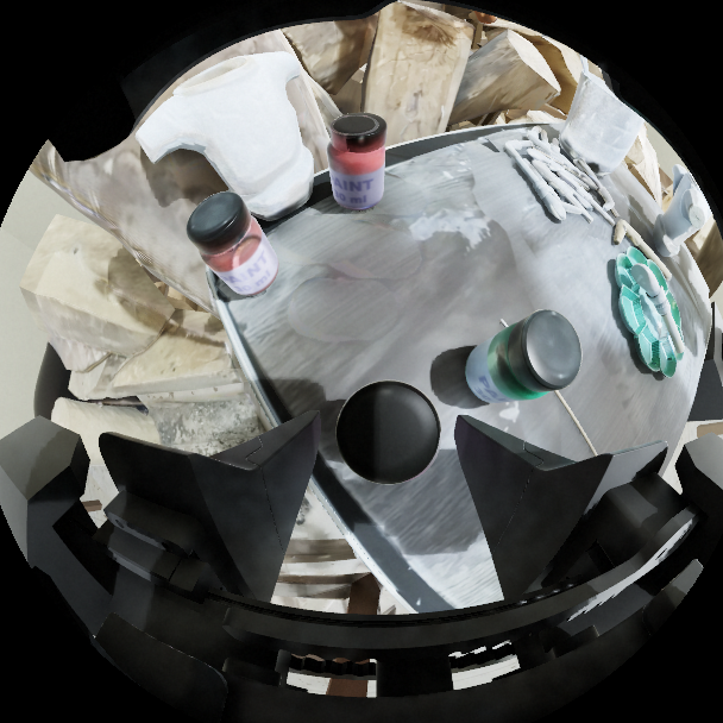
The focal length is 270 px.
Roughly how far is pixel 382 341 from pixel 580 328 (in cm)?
14.5

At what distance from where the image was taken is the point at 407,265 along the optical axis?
0.158 metres

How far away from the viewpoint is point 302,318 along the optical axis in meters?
0.153

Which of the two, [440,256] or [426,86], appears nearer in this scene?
[440,256]

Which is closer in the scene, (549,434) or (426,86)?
(549,434)

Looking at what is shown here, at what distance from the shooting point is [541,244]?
16.0 centimetres

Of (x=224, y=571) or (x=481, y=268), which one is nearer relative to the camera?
(x=224, y=571)

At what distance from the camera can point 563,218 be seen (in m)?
0.156

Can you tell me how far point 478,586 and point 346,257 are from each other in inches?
8.99

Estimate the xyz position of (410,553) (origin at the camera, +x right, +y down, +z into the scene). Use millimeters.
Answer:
(28, 110, 126)

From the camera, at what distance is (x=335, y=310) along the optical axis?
6.04 inches

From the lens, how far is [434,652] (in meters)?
0.019

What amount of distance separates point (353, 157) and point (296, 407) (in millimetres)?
143

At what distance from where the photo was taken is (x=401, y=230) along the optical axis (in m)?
0.163

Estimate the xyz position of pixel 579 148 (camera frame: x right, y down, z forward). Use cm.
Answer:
(23.7, -23.7, 15.9)

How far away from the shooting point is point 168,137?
8.1cm

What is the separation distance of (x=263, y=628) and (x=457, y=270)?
178mm
